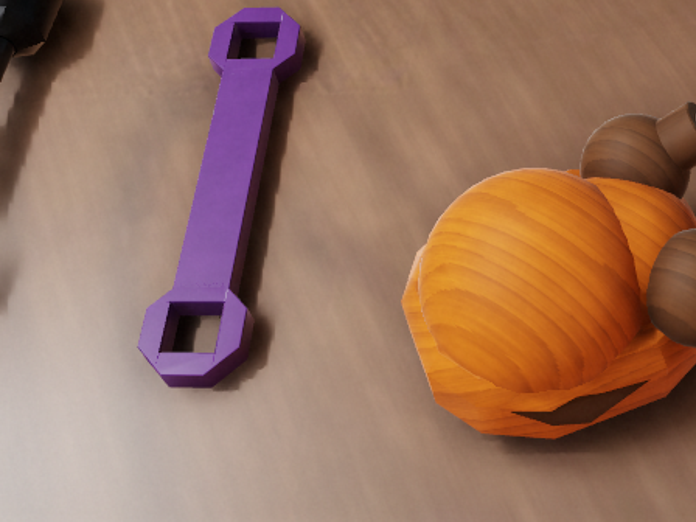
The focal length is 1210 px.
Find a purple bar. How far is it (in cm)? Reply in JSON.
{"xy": [208, 294], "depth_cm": 24.6}
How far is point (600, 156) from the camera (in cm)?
22.3
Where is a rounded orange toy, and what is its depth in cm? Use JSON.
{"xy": [558, 294], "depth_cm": 20.1}
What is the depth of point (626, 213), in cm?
21.3
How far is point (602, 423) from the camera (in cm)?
22.9
